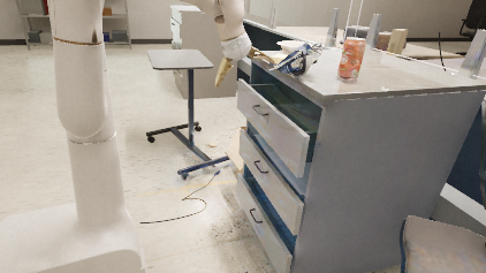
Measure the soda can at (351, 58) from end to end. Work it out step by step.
Physical size ≈ 12.2 cm
Edges: (347, 79), (356, 38)
Apparent size = √((356 - 347)² + (79 - 38)²) = 42 px
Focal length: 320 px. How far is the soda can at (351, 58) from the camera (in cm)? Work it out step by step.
Depth = focal length · physical size / apparent size = 320 · 12.2 / 42 = 93.0 cm
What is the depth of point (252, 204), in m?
1.481
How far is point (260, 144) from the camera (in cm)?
155.5
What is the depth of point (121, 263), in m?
1.160
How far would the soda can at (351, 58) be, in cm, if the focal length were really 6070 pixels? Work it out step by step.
Depth = focal length · physical size / apparent size = 6070 · 12.2 / 42 = 1763.2 cm
